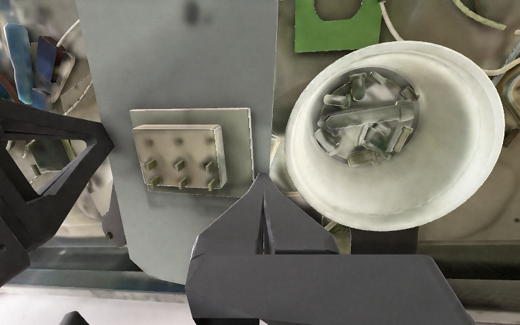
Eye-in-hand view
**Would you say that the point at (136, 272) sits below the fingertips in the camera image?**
Yes.

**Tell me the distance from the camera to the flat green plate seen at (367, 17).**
Close to 184 mm.

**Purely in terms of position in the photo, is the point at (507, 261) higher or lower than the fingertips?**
In the photo, the point at (507, 261) appears lower than the fingertips.

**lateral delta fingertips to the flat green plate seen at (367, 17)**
About 78 mm right.

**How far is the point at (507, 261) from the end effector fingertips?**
About 259 mm from the point at (507, 261).

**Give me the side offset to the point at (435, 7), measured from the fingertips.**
124 mm right, roughly.

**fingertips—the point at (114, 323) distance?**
About 270 mm.

